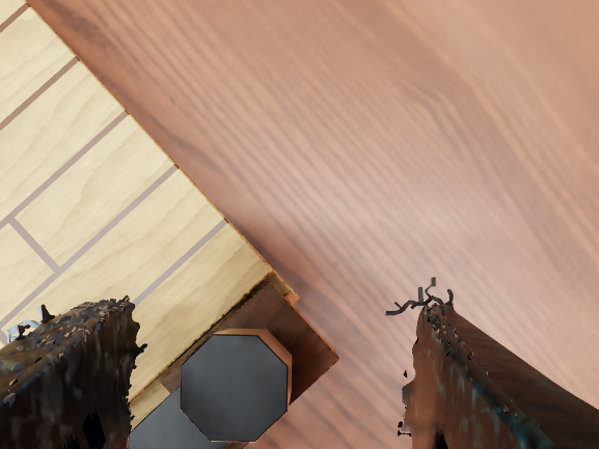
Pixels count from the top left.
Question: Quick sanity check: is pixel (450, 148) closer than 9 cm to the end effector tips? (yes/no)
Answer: No

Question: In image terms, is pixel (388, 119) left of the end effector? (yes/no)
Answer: No

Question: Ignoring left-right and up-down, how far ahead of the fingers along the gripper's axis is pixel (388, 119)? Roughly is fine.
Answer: 18 cm

